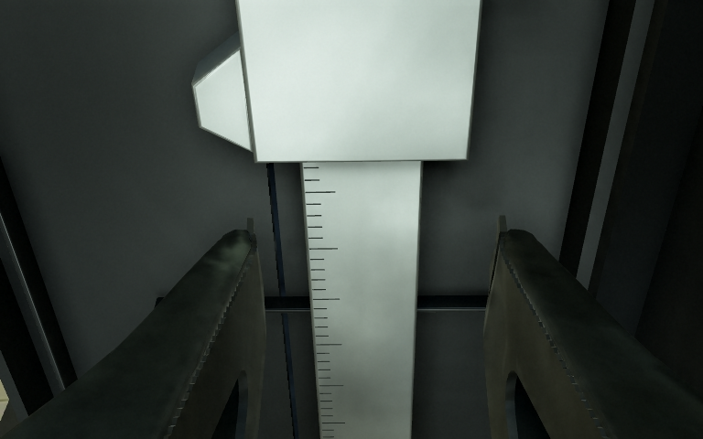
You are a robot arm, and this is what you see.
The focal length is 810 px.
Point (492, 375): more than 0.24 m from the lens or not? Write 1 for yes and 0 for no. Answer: 0
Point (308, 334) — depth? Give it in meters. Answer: It's 0.133 m away.
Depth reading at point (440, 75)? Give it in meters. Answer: Depth: 0.093 m.
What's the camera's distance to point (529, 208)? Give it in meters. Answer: Around 0.117 m.
